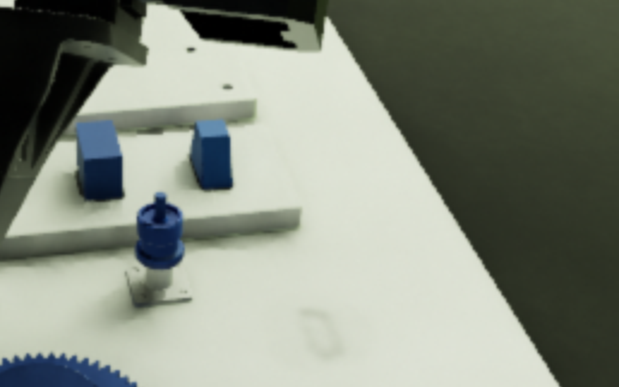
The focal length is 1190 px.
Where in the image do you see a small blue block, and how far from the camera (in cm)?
(209, 171), 37.8 cm

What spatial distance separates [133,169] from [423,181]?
99 mm

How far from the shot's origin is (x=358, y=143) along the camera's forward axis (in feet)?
1.398

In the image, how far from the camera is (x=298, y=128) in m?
0.431

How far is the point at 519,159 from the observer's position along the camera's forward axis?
17.24 inches

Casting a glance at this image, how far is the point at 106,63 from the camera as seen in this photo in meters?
0.302

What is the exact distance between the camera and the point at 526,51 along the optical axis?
0.505 metres

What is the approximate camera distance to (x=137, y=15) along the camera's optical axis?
0.283m

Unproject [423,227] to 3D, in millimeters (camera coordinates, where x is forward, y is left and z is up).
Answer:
(389, -36, -11)

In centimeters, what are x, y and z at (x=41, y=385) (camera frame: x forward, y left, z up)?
(28.7, 6.6, -4.7)

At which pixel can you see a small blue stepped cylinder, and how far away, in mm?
(149, 251), 339 mm

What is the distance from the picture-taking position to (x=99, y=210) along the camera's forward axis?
1.203ft

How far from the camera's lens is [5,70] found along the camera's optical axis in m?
0.261
